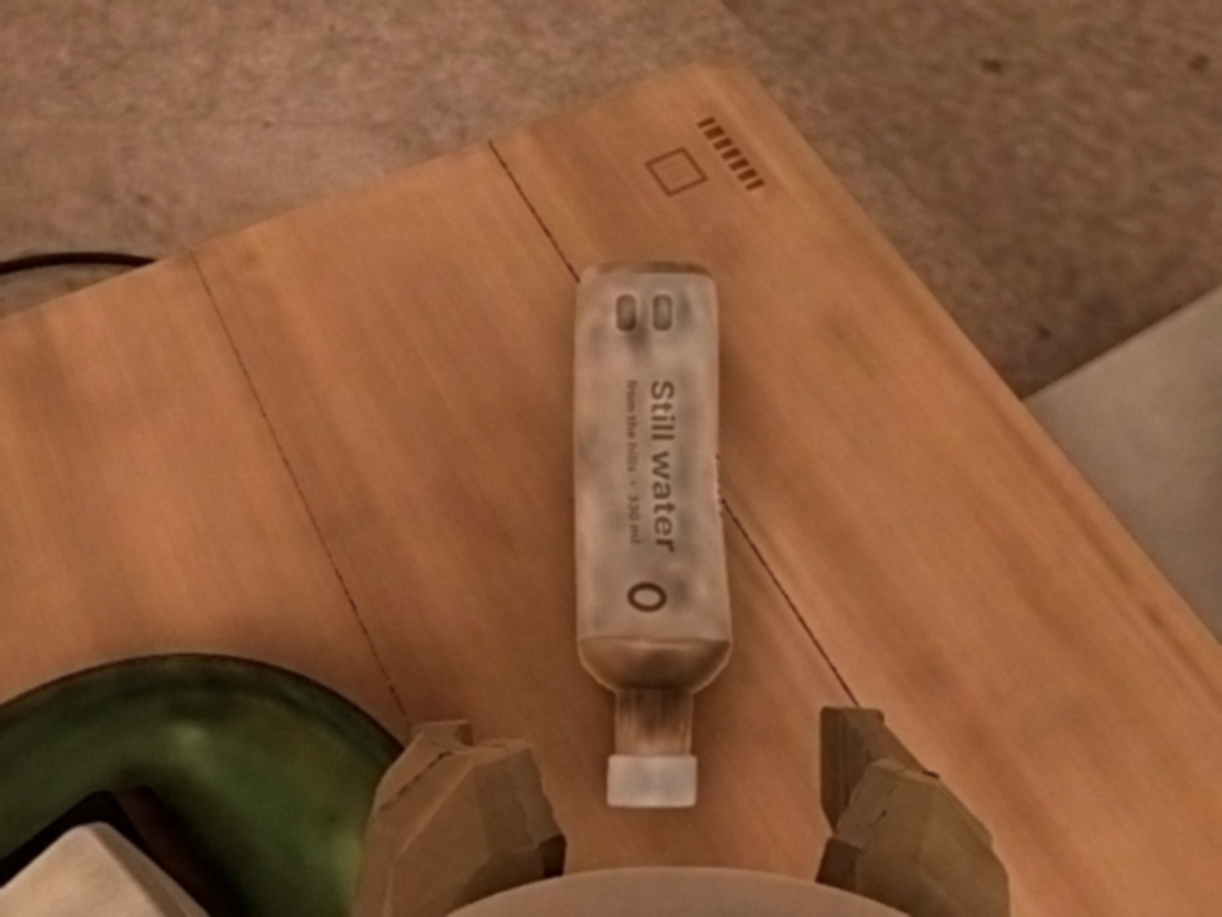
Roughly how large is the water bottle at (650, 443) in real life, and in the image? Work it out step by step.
Real size ≈ 18.6 cm
Endpoints: (646, 261), (657, 754)
Size in pixels = √((657 - 646)² + (754 - 261)²) = 493 px
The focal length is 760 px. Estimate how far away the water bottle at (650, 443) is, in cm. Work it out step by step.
Depth = focal length · real size / size in pixels = 760 · 18.6 / 493 = 28.7 cm
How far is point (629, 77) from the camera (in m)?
1.022
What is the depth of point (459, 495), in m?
0.323
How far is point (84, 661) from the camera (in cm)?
29.0
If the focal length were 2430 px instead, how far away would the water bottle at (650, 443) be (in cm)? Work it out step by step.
Depth = focal length · real size / size in pixels = 2430 · 18.6 / 493 = 91.7 cm
